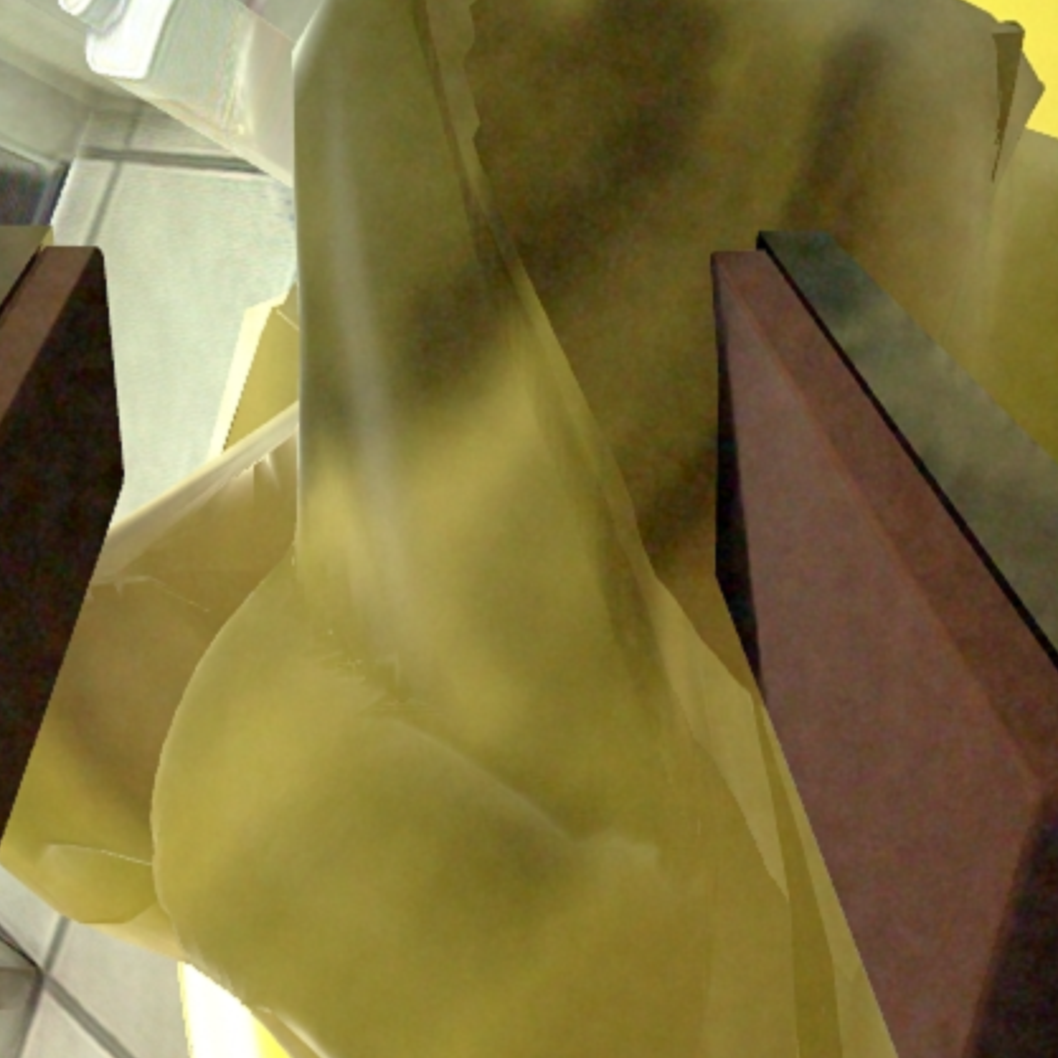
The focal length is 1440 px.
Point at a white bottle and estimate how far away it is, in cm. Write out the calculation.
Position in the image: (168, 13)
Opposite edges: (179, 118), (246, 5)
Size in the image = √((246 - 179)² + (118 - 5)²) = 131 px
Physical size ≈ 8.2 cm
Distance = focal length · physical size / size in the image = 1440 · 8.2 / 131 = 90.1 cm
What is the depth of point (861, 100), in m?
0.094
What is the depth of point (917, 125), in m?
0.098
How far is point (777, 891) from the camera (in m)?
0.073
